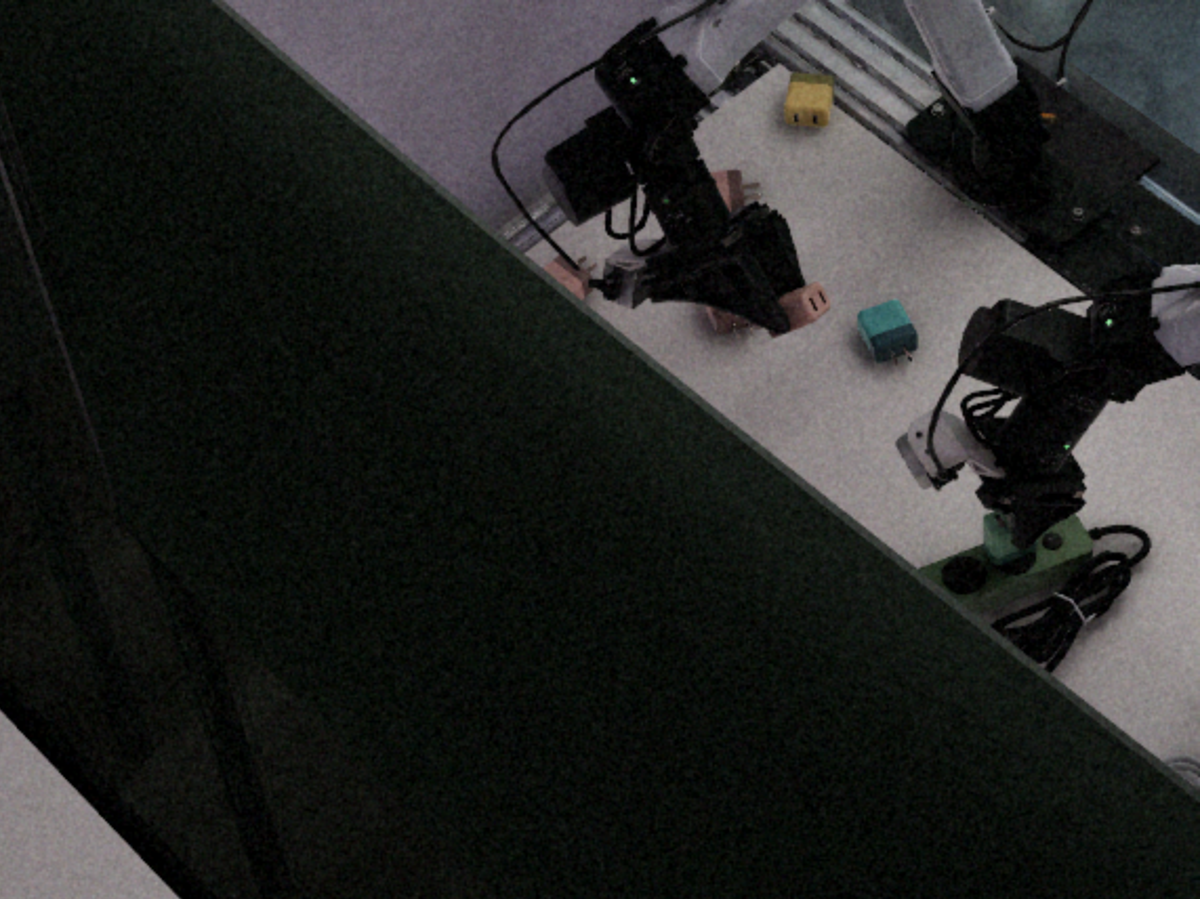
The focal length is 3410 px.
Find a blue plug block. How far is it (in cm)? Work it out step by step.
Position in the image: (892, 326)
Opposite edges: (875, 306), (900, 356)
Span in pixels = √((900 - 875)² + (356 - 306)²) = 56 px
Physical span ≈ 4.9 cm
Depth = focal length · physical span / span in pixels = 3410 · 4.9 / 56 = 298.4 cm
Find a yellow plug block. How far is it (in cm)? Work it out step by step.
Position in the image: (810, 106)
Opposite edges: (805, 125), (812, 73)
Span in pixels = √((812 - 805)² + (125 - 73)²) = 52 px
Physical span ≈ 5.0 cm
Depth = focal length · physical span / span in pixels = 3410 · 5.0 / 52 = 327.9 cm
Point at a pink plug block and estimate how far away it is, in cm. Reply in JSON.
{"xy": [810, 301], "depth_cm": 281.0}
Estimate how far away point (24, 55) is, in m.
2.449
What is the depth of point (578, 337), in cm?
192.5
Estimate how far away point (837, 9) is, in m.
3.254
